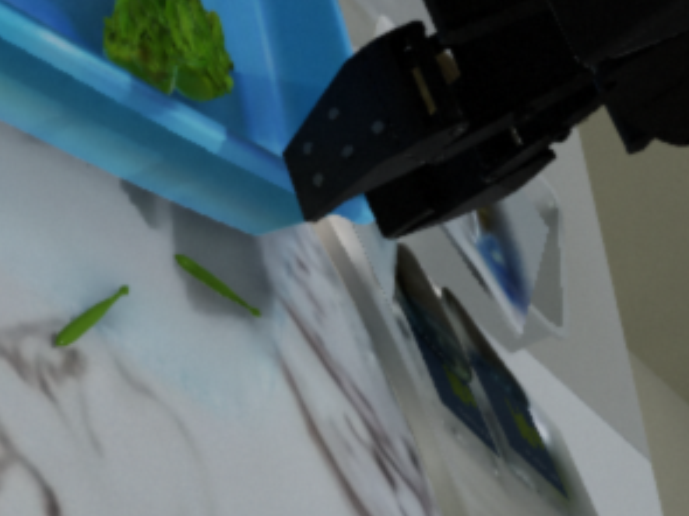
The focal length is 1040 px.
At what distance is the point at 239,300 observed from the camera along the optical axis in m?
0.403

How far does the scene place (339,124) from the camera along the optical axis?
323mm

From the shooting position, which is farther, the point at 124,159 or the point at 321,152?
the point at 124,159

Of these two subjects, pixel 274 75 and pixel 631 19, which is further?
pixel 274 75

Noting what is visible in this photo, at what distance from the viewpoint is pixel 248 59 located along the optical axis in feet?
1.621

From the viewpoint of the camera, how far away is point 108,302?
34.2 cm

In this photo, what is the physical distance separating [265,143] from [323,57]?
0.049 meters

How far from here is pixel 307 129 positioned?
0.337 metres

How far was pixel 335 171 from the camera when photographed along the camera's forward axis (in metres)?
0.325

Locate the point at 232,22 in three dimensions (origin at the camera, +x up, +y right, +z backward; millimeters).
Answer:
(116, -55, -510)

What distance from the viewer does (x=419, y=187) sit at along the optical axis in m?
0.359

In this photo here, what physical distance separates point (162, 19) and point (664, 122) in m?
0.211

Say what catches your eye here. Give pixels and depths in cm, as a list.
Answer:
- green soft lure (190,269): 38.8 cm

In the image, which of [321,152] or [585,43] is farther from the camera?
[321,152]

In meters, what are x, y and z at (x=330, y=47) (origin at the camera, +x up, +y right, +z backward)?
(0.096, -0.007, -0.476)

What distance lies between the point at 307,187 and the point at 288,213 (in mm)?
80

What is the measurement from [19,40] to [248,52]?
0.209m

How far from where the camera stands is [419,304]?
0.481 m
